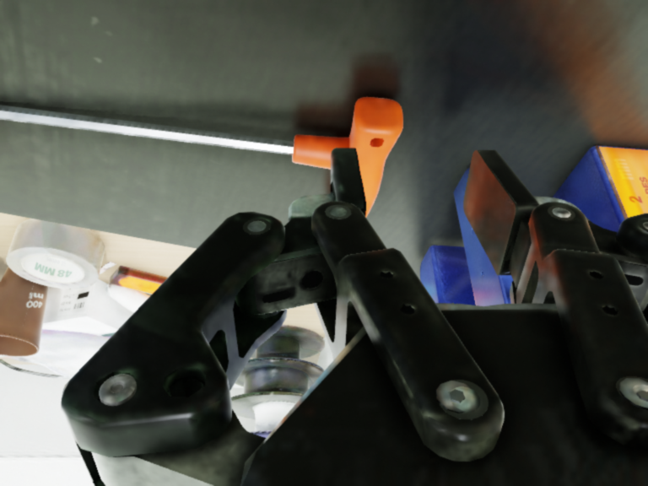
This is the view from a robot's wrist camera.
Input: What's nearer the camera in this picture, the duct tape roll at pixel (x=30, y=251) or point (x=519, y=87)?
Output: Point (x=519, y=87).
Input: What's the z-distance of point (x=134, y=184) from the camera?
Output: About 23.5 cm.
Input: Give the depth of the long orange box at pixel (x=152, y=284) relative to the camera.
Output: About 81.7 cm.
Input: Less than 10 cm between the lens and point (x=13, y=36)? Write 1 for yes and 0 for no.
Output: 0
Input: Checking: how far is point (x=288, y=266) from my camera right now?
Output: About 11.3 cm.
